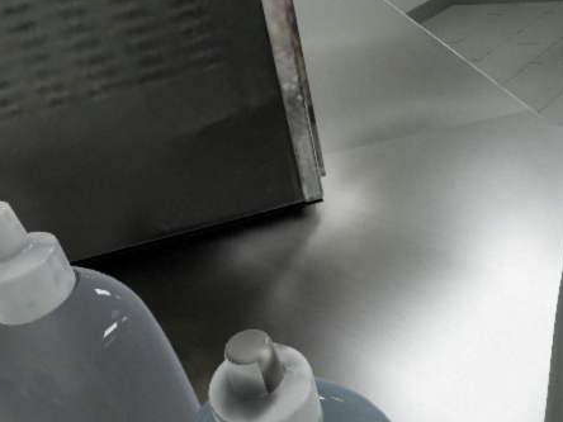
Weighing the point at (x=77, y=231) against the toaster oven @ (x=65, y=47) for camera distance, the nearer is the toaster oven @ (x=65, y=47).
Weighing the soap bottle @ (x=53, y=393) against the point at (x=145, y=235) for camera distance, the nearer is the soap bottle @ (x=53, y=393).
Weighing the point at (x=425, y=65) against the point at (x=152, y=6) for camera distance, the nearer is the point at (x=152, y=6).
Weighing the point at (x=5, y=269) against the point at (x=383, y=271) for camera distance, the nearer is the point at (x=5, y=269).
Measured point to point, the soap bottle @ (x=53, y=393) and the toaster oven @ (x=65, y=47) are 0.408 m apart.
